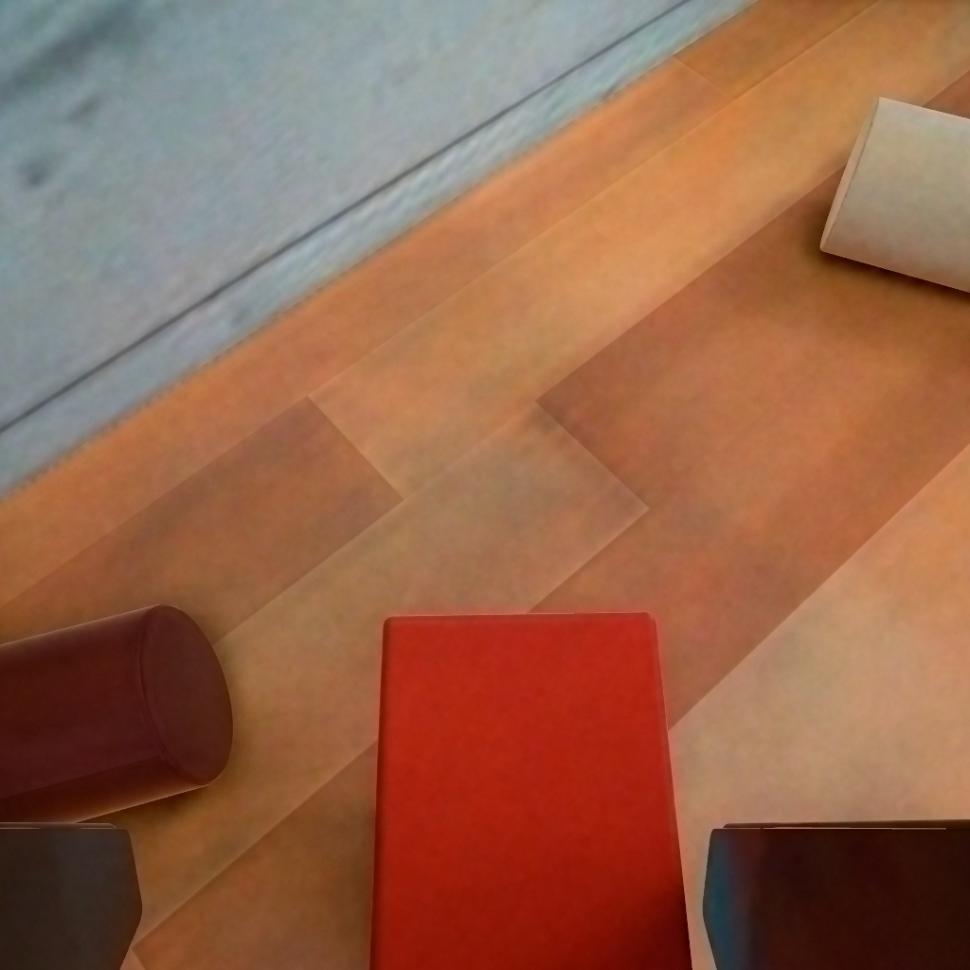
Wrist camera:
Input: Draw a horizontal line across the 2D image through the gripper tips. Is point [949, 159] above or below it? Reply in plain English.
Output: Point [949, 159] appears above the gripper tips in the 2D image.
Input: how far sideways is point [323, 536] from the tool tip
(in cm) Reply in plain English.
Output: The off-center distance of point [323, 536] from the gripper centerline is 2.2 cm to the left.
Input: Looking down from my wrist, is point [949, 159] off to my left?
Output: No.
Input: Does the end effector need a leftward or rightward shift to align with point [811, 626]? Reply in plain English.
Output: To line up with point [811, 626], the gripper must shift right.
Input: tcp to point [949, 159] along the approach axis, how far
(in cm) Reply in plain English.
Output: Along where the gripper points, the separation between its tips and point [949, 159] is 9.9 cm.
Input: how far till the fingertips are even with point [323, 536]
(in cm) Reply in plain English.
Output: Looking down the gripper's axis, the fingertips are behind point [323, 536] by 7.4 cm.
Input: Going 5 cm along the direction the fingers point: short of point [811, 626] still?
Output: Yes.
